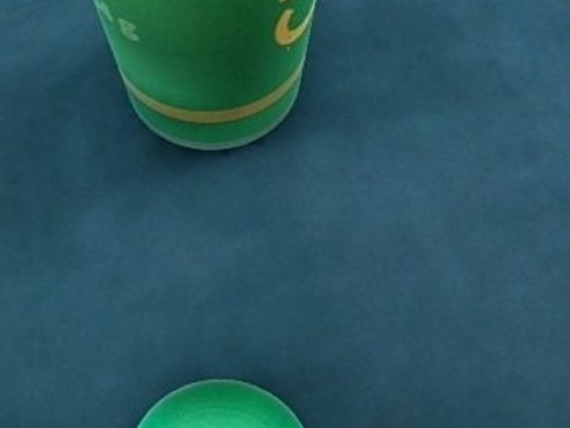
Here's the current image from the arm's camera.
- Figure out the depth difference between pixel 339,2 and the closer pixel 234,115
a) 8.4 cm b) 4.7 cm
- b)
- Is the distance from the camera to pixel 63,36 greater than the distance to pixel 55,360?
a) Yes b) No
- a)
- Need the farther of pixel 118,36 and pixel 478,388 from the camera.
a) pixel 118,36 b) pixel 478,388
- b)
- I'd like the distance from the camera to pixel 541,193.
a) 29.5 cm b) 19.9 cm
- b)
- Estimate, in the real 3D scene, the distance from pixel 55,360 to pixel 478,388.
a) 3.5 cm b) 14.4 cm c) 7.1 cm
- b)
- What is the Euclidean distance between pixel 118,36 and pixel 234,115?
a) 3.1 cm b) 4.6 cm
- b)
- how far between pixel 339,2 and pixel 541,193
a) 6.3 cm b) 11.0 cm
- b)
